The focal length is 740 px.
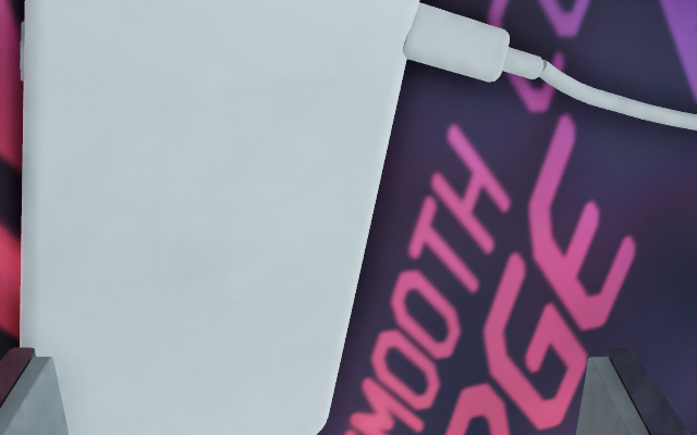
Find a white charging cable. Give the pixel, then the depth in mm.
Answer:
(583,89), 168 mm

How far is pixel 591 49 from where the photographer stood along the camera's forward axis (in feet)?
0.563

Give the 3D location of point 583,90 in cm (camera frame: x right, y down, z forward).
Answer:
(5.3, -2.9, 16.8)

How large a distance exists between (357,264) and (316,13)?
5.7 centimetres

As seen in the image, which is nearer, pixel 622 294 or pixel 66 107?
pixel 66 107

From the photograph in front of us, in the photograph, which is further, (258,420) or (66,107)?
(258,420)

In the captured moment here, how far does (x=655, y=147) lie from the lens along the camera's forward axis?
18.9 cm

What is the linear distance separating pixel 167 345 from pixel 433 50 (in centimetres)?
8.6

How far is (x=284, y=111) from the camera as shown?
0.148 m

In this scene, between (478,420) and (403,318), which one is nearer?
(403,318)

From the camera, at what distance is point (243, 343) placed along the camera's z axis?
0.555ft

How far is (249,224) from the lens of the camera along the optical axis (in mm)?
157

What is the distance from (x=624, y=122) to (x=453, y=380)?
0.082 metres

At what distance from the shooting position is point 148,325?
0.161 metres

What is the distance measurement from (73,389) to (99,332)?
0.62 inches

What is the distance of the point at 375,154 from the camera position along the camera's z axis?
0.517ft

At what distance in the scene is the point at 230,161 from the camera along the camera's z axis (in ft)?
0.490

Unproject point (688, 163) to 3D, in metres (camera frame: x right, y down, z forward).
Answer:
(0.089, -0.014, 0.194)
